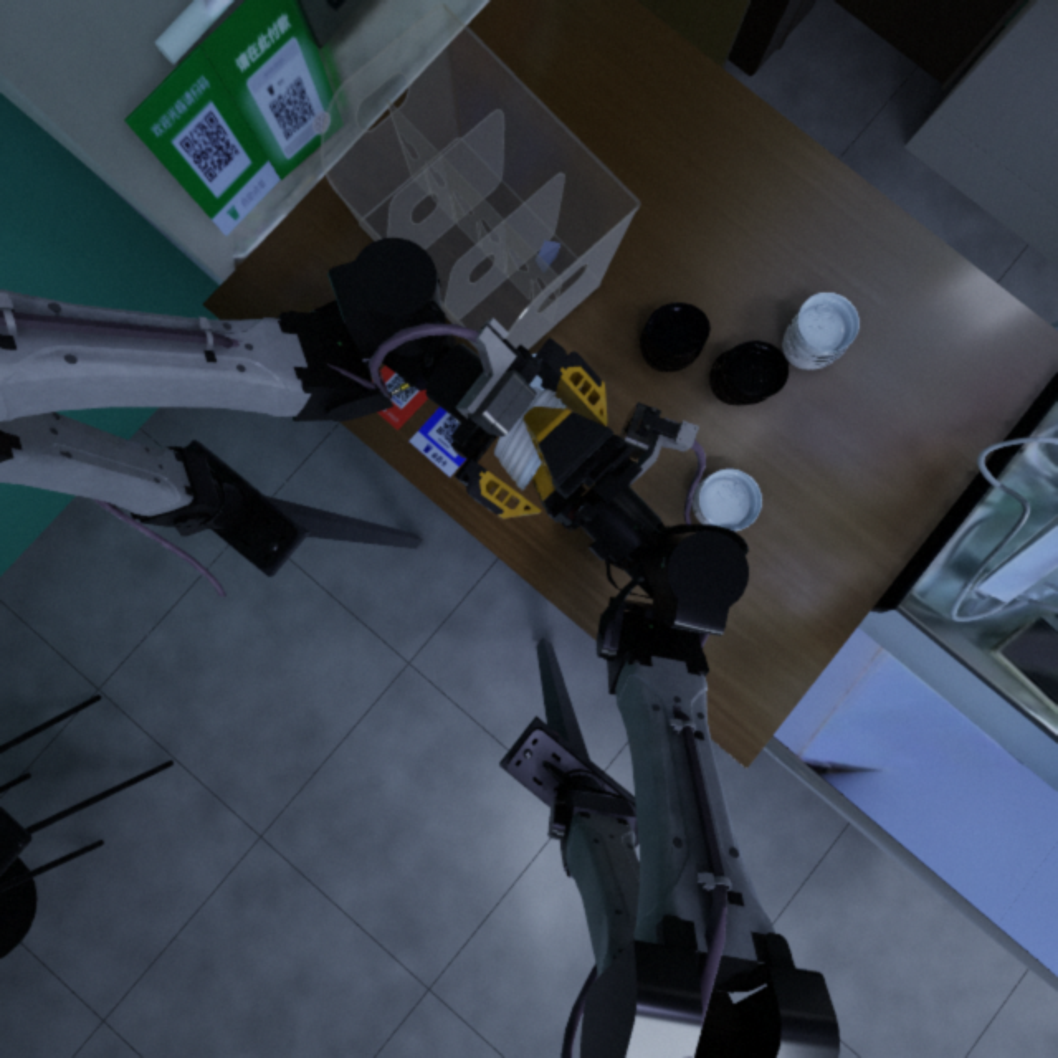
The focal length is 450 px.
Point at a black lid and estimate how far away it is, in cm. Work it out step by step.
Pixel: (675, 328)
Edge pixels: (657, 309), (697, 348)
Apparent size = √((697 − 657)² + (348 − 309)²) = 56 px
Physical size ≈ 7.8 cm
Depth = focal length × physical size / apparent size = 450 × 7.8 / 56 = 62.7 cm
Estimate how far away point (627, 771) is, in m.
1.648
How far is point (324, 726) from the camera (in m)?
1.647
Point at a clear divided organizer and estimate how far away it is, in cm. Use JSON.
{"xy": [490, 243], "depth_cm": 56.9}
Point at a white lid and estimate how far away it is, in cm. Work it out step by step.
Pixel: (741, 508)
Edge pixels: (699, 489), (760, 507)
Apparent size = √((760 − 699)² + (507 − 489)²) = 64 px
Physical size ≈ 8.1 cm
Depth = focal length × physical size / apparent size = 450 × 8.1 / 64 = 57.0 cm
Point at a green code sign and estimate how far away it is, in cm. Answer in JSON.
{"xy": [273, 101], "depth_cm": 53.3}
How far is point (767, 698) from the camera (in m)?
0.630
